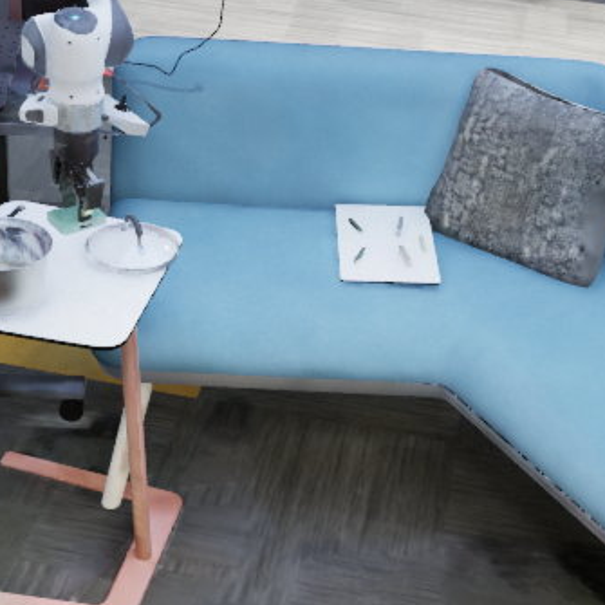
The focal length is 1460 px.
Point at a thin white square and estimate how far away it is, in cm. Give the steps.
Pixel: (374, 241)
Edge pixels: (337, 243), (433, 245)
Apparent size = sqrt((433 - 337)^2 + (245 - 243)^2) = 96 px
True size ≈ 19.5 cm
Distance from the camera = focal length * true size / apparent size = 1460 * 19.5 / 96 = 296.6 cm
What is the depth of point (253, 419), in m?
3.227
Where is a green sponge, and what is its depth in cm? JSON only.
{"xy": [65, 215], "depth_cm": 238.8}
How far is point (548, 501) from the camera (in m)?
3.046
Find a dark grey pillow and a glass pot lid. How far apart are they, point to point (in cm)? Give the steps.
Dark grey pillow: pixel (517, 190), depth ≈ 295.0 cm
Glass pot lid: pixel (130, 253), depth ≈ 255.8 cm
Gap across the image ≈ 76.3 cm
Depth gap = 295.0 - 255.8 = 39.2 cm
Straight-line distance = sqrt(gap across the image^2 + depth gap^2) = sqrt(76.3^2 + 39.2^2) = 85.8 cm
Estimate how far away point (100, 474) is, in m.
3.026
